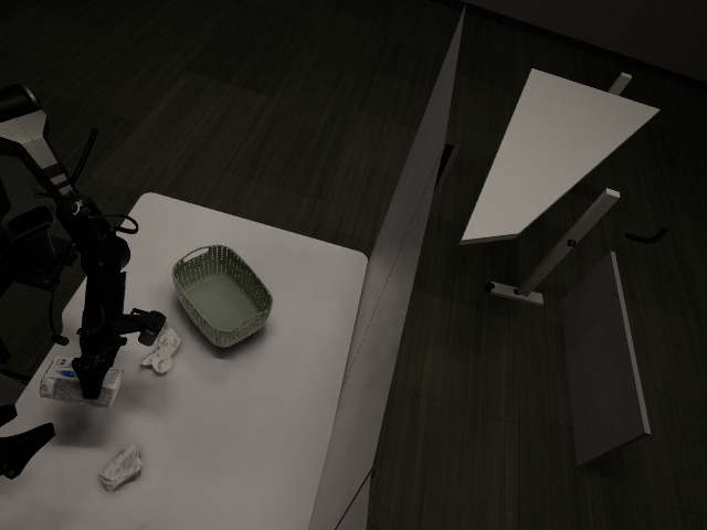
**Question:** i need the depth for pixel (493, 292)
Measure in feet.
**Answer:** 7.7ft.

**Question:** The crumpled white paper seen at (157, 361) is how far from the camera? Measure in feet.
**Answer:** That's 3.3ft.

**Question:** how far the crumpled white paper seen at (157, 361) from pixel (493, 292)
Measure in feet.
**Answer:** Looks like 5.5ft.

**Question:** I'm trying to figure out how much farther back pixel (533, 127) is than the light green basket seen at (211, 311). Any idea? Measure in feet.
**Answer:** 2.6ft more distance.

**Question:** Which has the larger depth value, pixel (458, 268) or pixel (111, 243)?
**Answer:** Looks like pixel (458, 268).

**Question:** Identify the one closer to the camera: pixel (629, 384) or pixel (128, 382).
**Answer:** That would be pixel (128, 382).

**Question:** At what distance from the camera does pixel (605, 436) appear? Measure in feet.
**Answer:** 5.9ft.

